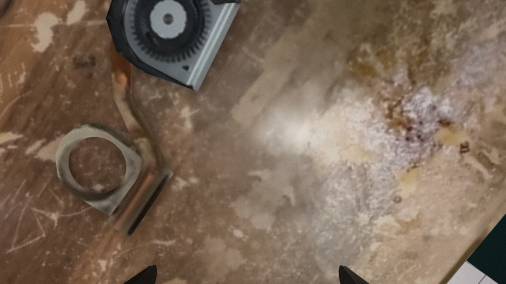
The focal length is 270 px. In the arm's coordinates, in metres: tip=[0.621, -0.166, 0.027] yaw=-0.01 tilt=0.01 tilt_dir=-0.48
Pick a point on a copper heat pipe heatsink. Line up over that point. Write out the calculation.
Copper heat pipe heatsink: pixel (144, 151)
Going straight down, the gripper lands at: (248, 207)
Error right in the picture ≈ -0.057 m
Error up in the picture ≈ 0.033 m
Picture right, in the arm's axes = (cos(yaw), sin(yaw)) = (cos(-0.01), sin(-0.01)) = (1.000, -0.010)
Picture up, in the arm's axes = (-sin(yaw), cos(yaw)) = (0.010, 1.000)
Move = error right · picture right + error up · picture up = -0.057 · (1.000, -0.010) + 0.033 · (0.010, 1.000) = (-0.057, 0.034) m
Goal = tip + move = (0.621, -0.166) + (-0.057, 0.034) = (0.564, -0.132) m
Distance to move = √((-0.057)² + 0.034²) = 0.066 m
Lined up already (within 0.02 m)? 0.066 ≥ 0.02, so no
